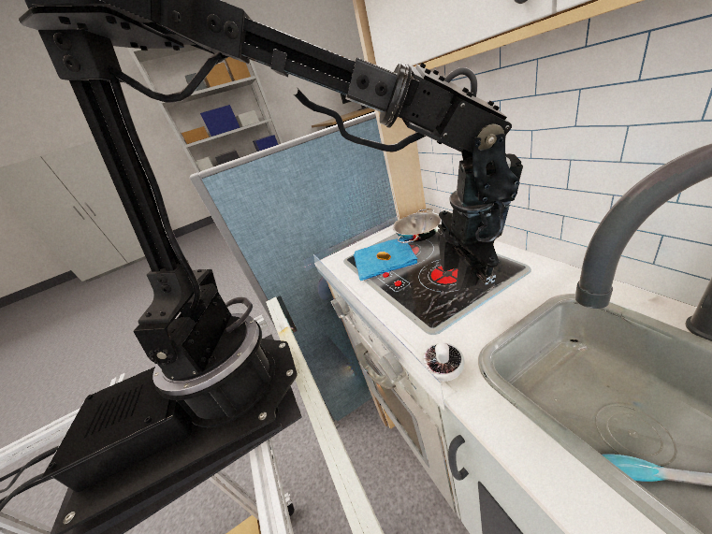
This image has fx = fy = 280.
Checking: how far is the toy oven door at x=411, y=422 from my camera right now?
20.4 in

Checking: how far is the silver metal pan at x=405, y=226 from my camera right now?
23.8 in

Checking: how far is the blue cloth at x=376, y=266 from my camera right now?
20.2 in

Checking: how far is pixel x=605, y=461 from my camera right now?
8.3 in

Checking: how far is pixel x=614, y=357 from my camera right now?
13.1 in

Checking: how far is pixel x=452, y=339 from my camera right now?
13.6 in

What's the range from the camera to pixel x=460, y=384?
11.6 in

